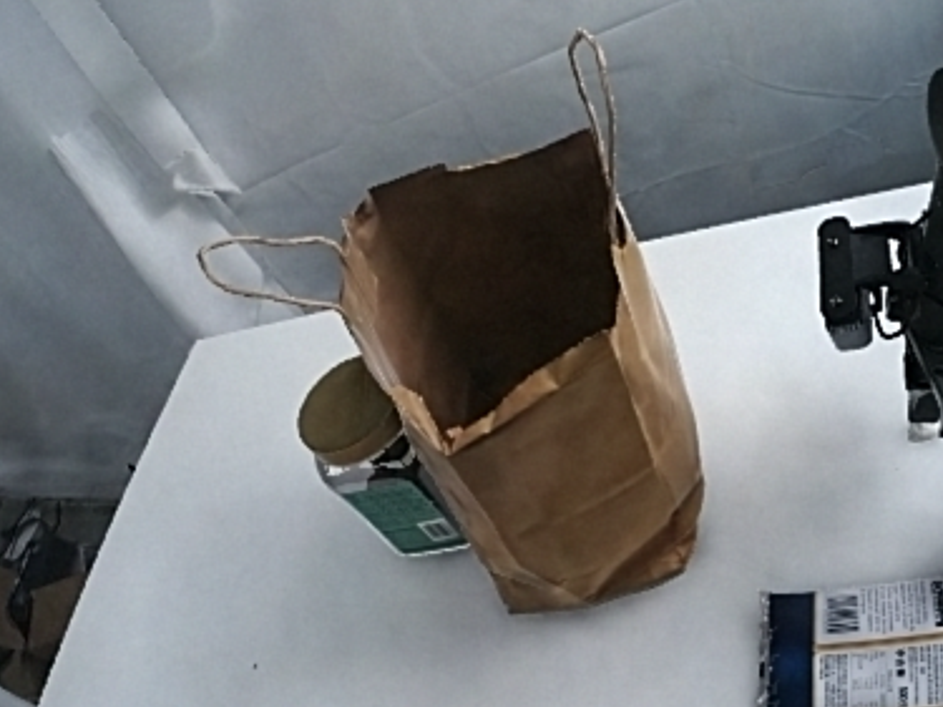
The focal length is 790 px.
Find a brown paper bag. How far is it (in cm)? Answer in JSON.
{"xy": [567, 421], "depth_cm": 39.8}
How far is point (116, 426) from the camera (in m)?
1.40
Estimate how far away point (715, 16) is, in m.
0.80
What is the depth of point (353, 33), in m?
0.89
